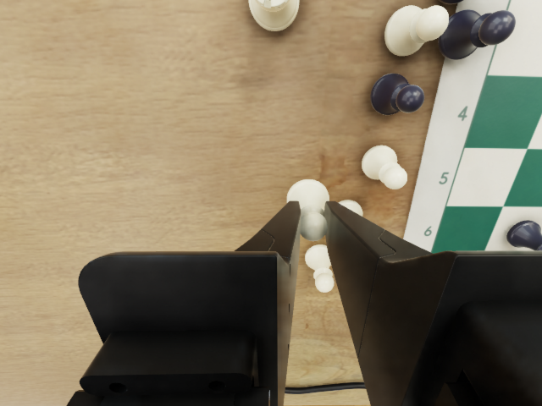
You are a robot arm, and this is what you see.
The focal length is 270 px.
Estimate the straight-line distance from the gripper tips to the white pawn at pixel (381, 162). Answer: The fingertips are 5.9 cm from the white pawn at pixel (381, 162).
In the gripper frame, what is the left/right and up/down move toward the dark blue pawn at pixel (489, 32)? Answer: Aligning the claw with the dark blue pawn at pixel (489, 32) in the gripper's frame takes 7.0 cm to the right and 6.8 cm up.
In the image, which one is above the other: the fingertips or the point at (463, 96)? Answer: The point at (463, 96) appears above the fingertips in the image.
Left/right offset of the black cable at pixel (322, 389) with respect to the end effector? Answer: Around 2.3 cm to the right.
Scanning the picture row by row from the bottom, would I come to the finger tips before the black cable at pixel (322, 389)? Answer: No.
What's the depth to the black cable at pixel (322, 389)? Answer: It's about 25.5 cm away.
